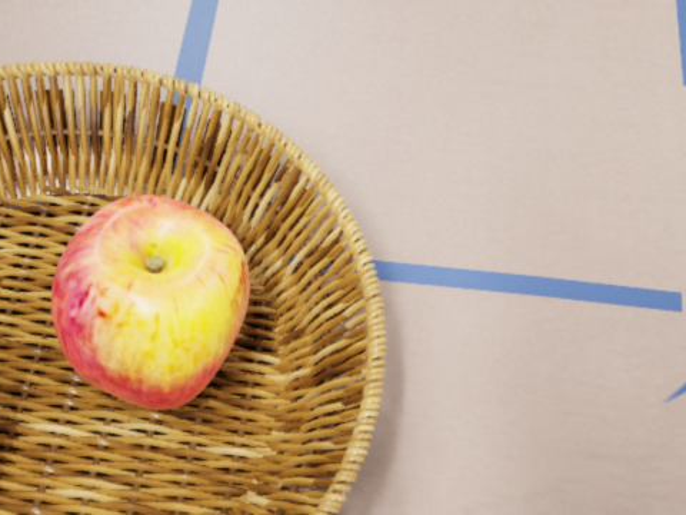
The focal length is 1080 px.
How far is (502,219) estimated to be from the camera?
18.52 inches

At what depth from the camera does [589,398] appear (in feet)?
1.402

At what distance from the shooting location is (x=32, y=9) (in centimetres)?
52.7

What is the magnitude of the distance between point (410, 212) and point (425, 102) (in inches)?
2.46

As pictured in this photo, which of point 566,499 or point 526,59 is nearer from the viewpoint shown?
point 566,499

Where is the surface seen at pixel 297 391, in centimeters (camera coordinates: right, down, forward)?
(-1.7, 5.1, 40.9)

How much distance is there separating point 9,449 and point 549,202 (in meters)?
0.246

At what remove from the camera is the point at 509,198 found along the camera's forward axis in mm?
477

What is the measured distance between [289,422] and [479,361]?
0.272 ft

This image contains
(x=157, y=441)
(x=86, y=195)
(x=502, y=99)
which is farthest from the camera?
(x=502, y=99)

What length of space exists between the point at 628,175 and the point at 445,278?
10.2cm

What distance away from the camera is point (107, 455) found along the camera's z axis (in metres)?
0.402

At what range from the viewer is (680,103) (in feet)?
1.663

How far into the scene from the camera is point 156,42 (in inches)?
20.41

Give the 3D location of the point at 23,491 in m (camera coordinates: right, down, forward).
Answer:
(-0.115, 0.084, 0.395)

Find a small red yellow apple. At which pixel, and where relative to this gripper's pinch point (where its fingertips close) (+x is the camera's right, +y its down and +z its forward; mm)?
(129, 269), offset (-77, -8, 249)

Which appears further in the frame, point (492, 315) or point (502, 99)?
point (502, 99)

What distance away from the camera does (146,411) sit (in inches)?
16.17
